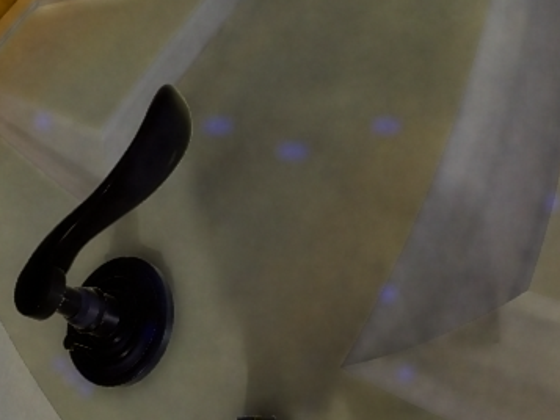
<question>Distance, point (518, 206) to point (281, 287) (cm)? Reply in plain English.</question>
<answer>That's roughly 9.6cm.</answer>
<question>What distance is point (286, 50) from the camera at (cm)? Reply in plain English.</question>
<answer>Its depth is about 22.1cm.</answer>
<question>If I'm looking through this camera, how far away is point (485, 242) (cm)? Reply in plain English.</question>
<answer>Estimated at 14.2cm.</answer>
